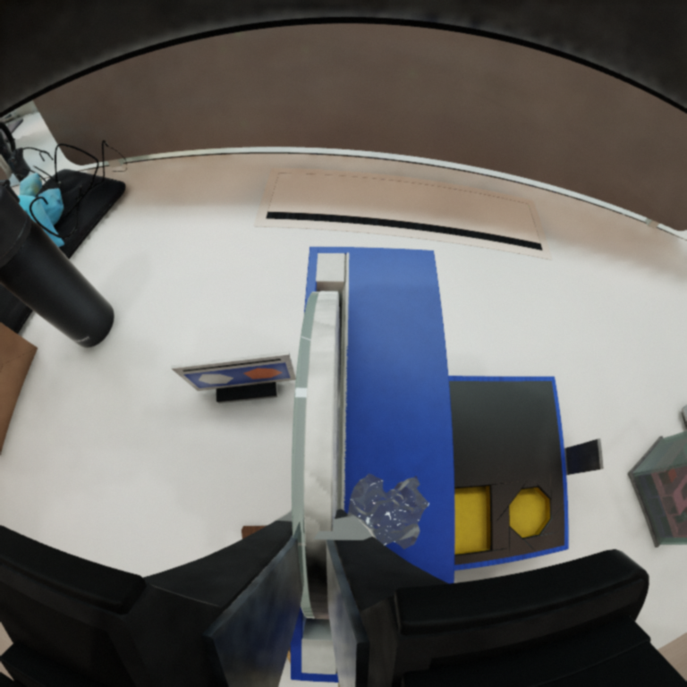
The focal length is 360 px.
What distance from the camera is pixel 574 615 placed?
0.065ft

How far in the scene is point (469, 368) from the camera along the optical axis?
0.356 m

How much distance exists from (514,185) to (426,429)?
0.519 meters

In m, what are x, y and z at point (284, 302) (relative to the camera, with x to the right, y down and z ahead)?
(-0.063, -0.044, 0.378)

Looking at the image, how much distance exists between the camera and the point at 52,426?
306 millimetres

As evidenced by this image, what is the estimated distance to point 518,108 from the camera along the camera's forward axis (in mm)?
356

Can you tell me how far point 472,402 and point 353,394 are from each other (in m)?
0.206

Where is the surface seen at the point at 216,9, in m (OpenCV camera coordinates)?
(-0.006, -0.016, 0.011)

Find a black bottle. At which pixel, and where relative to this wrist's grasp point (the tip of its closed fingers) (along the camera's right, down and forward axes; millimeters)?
(65, 284), offset (-261, -109, 174)

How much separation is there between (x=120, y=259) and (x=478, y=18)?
498mm

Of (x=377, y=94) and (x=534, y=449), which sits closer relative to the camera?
(x=534, y=449)

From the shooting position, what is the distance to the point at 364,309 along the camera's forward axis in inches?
5.30

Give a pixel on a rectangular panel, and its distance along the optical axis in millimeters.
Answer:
[237,377], 309 millimeters

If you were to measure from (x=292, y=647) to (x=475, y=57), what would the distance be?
51.6cm

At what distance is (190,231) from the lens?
41.6cm

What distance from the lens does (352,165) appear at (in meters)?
0.474

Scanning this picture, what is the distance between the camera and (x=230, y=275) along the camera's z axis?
389 mm

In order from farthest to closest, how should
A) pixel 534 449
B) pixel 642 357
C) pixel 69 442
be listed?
pixel 642 357 > pixel 69 442 > pixel 534 449

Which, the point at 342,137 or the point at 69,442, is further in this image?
the point at 342,137
